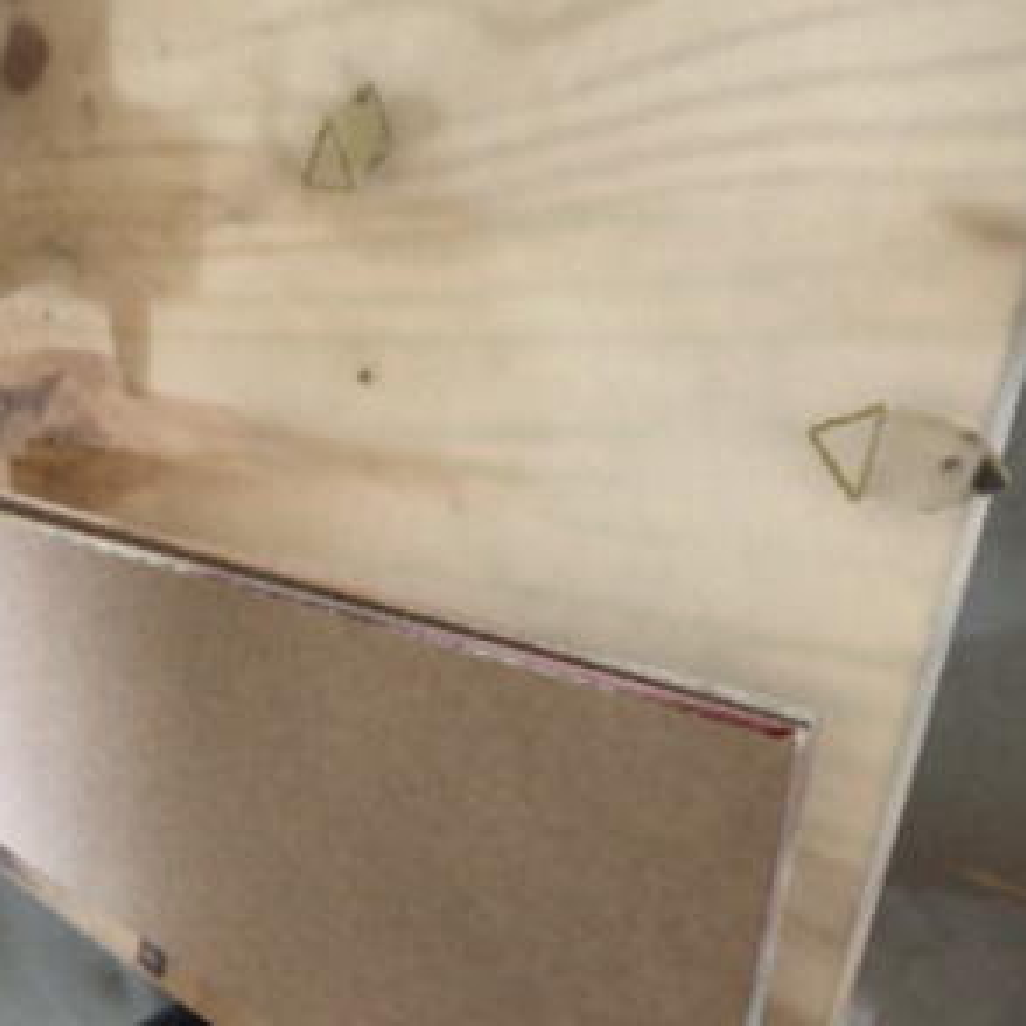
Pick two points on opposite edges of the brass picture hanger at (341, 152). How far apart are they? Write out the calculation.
Physical size ≈ 2.7 cm
Edge pixels: (306, 188), (384, 110)
Apparent size = √((384 − 306)² + (188 − 110)²) = 110 px
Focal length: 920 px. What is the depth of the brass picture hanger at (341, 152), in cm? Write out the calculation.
Depth = focal length × physical size / apparent size = 920 × 2.7 / 110 = 22.6 cm
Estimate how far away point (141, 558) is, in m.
0.246
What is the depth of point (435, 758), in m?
0.197
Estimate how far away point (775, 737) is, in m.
0.150
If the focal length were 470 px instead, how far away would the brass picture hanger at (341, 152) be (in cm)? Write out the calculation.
Depth = focal length × physical size / apparent size = 470 × 2.7 / 110 = 11.5 cm
